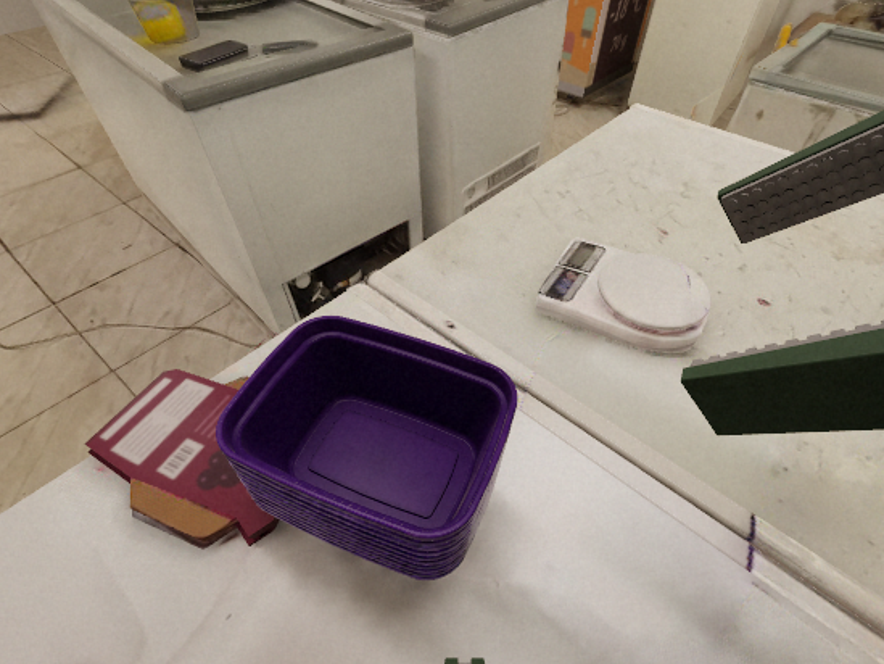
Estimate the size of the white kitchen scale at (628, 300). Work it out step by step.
Actual size: about 17.6 cm
Edges: (547, 276), (708, 316)
Apparent size = sqrt((708 - 547)^2 + (316 - 276)^2) = 166 px
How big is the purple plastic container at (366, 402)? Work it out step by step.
Actual size: about 16.9 cm
Edges: (249, 375), (495, 467)
Apparent size = sqrt((495 - 249)^2 + (467 - 375)^2) = 263 px
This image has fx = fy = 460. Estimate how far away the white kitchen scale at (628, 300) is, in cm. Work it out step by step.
Distance = focal length * actual size / apparent size = 460 * 17.6 / 166 = 48.8 cm
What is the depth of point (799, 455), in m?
0.420
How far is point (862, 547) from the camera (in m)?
0.369
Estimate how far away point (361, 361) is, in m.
0.343
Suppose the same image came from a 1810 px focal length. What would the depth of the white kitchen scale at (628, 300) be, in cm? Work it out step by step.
Distance = focal length * actual size / apparent size = 1810 * 17.6 / 166 = 191.9 cm
